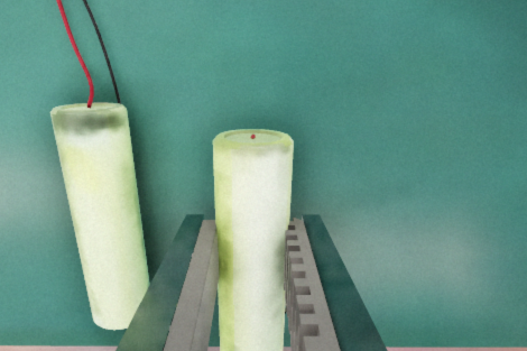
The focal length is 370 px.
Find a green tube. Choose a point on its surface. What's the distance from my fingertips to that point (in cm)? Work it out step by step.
Where the fingertips would meet: at (253, 244), depth ≈ 7.7 cm
Green tube: at (79, 144), depth ≈ 7.2 cm
Forward = object depth - fingertip depth = 7.2 - 7.7 = -0.5 cm
Right of the fingertips ≈ -3.3 cm
Down from the fingertips ≈ -2.0 cm
Distance = √(forward² + right² + down²) = √((-0.5)² + (-3.3)² + (-2.0)²) = 3.9 cm
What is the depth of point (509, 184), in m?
0.091
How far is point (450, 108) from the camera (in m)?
0.084
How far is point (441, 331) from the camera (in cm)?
10.9
